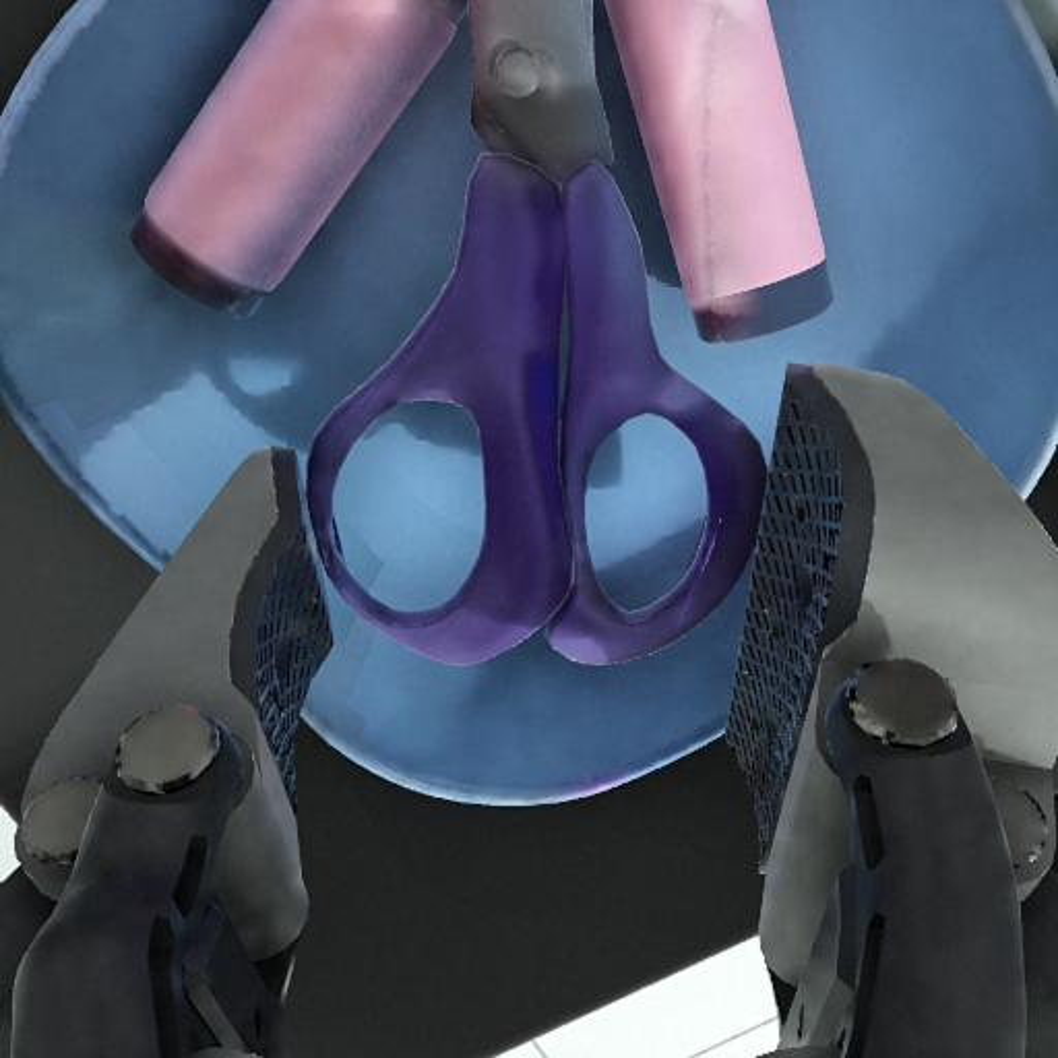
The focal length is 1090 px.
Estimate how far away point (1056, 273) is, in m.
0.131
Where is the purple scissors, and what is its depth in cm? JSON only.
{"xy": [614, 362], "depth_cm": 12.5}
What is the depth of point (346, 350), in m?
0.157
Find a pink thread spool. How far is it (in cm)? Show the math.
Pixel: (744, 127)
Endpoints: (653, 176), (797, 137)
Apparent span = sqrt((797 - 653)**2 + (176 - 137)**2) = 149 px
True span ~ 1.8 cm
Distance = focal length * true span / apparent span = 1090 * 1.8 / 149 = 13.2 cm
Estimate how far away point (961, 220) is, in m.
0.140
